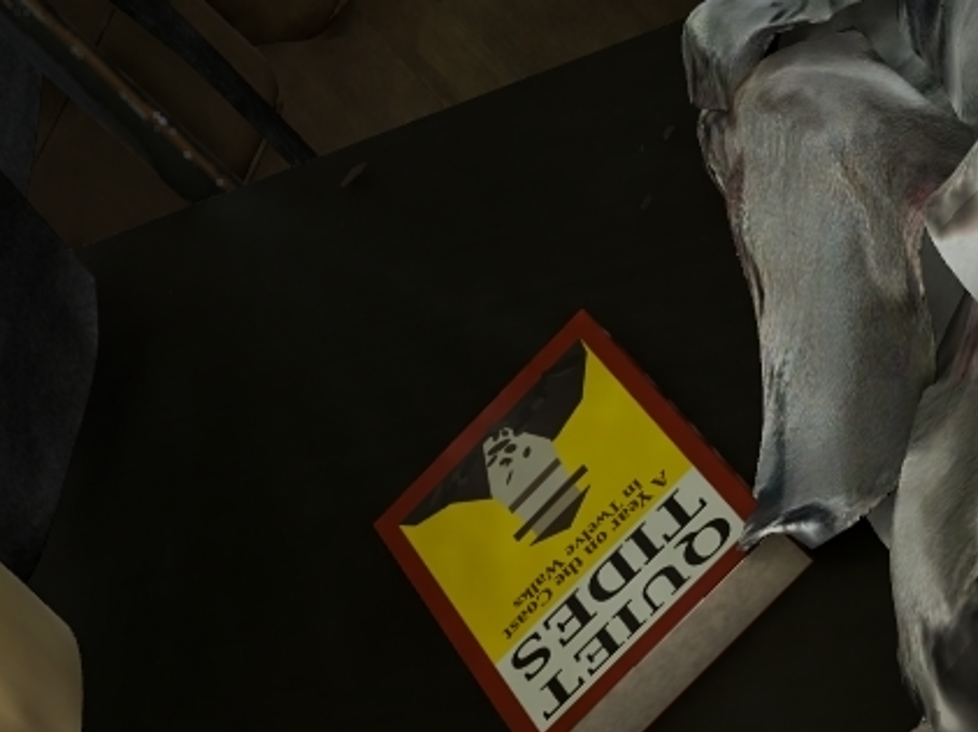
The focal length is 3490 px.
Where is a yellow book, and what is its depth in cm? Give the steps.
Pixel: (591, 510)
Endpoints: (468, 666), (701, 433)
Size in pixels = √((701 - 468)² + (666 - 433)²) = 330 px
Actual size ≈ 10.7 cm
Depth = focal length · actual size / size in pixels = 3490 · 10.7 / 330 = 113.2 cm
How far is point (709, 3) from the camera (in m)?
1.215
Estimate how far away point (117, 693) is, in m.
1.323
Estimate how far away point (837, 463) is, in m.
1.058
